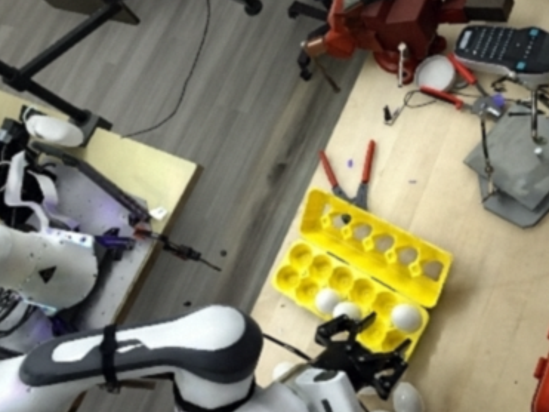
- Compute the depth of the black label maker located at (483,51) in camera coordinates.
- 969 millimeters
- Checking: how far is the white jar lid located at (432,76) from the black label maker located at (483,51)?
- 110 millimeters
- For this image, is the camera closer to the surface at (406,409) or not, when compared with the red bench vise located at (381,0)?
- yes
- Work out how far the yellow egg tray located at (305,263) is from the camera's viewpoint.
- 1047 millimeters
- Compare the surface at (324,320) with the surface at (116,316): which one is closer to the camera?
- the surface at (324,320)
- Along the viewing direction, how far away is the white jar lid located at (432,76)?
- 1042 millimeters
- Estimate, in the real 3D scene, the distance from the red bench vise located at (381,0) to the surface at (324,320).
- 598 millimeters
